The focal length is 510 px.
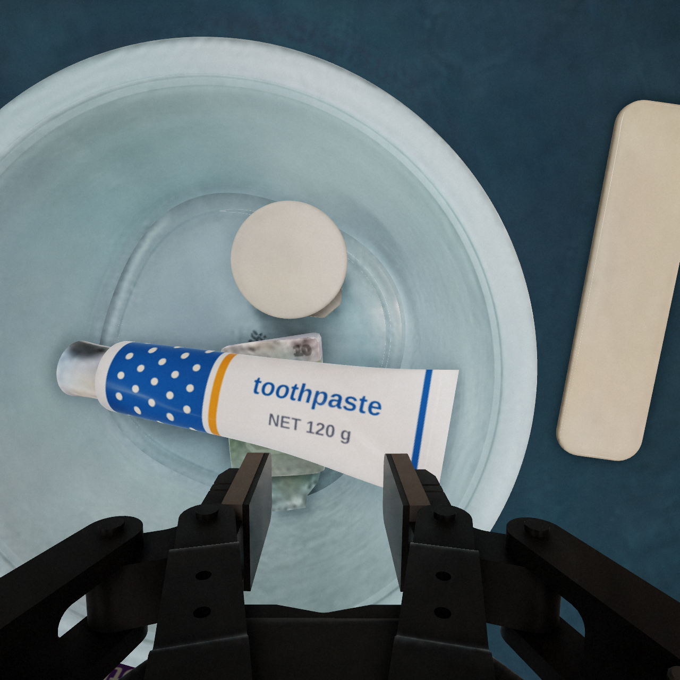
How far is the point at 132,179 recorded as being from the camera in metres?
0.24

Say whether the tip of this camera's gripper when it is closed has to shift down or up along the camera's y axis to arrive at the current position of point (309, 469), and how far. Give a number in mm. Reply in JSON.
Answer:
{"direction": "down", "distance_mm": 23}

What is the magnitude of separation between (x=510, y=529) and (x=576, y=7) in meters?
0.28

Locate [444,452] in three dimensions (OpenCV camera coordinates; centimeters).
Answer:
(4.8, 5.1, 23.1)

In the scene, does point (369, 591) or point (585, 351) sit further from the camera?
point (585, 351)

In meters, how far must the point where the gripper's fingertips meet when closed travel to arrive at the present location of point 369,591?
0.09

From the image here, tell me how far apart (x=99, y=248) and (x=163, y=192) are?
4.4 cm

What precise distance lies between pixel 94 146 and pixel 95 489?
16.6cm

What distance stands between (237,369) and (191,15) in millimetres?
190

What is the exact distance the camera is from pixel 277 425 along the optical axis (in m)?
0.23

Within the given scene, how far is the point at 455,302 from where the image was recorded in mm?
227

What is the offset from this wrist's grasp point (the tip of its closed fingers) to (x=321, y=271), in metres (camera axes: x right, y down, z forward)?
(-0.005, -0.077, 0.084)

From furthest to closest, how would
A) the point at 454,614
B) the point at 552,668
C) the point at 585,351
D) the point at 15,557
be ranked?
1. the point at 585,351
2. the point at 15,557
3. the point at 552,668
4. the point at 454,614

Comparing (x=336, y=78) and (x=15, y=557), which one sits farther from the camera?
(x=15, y=557)

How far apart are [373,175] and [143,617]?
0.18 meters

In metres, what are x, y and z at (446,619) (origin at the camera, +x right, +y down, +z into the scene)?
(0.015, 0.040, 0.072)

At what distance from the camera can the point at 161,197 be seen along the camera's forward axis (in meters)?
0.27

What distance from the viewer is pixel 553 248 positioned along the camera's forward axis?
0.28 metres

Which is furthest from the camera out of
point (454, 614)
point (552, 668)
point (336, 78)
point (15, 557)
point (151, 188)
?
point (151, 188)

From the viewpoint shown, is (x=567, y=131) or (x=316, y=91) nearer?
(x=316, y=91)

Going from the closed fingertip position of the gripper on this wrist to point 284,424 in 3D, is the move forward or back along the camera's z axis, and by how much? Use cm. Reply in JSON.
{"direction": "forward", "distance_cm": 7.7}

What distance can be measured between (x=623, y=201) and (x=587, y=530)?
7.40 inches

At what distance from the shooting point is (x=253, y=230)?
0.23 m

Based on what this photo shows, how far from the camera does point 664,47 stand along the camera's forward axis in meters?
0.27

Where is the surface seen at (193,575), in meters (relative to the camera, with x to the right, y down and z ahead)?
(-0.023, 0.038, 0.081)

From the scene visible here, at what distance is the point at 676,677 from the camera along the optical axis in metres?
0.07

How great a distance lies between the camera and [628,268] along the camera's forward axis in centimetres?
27.6
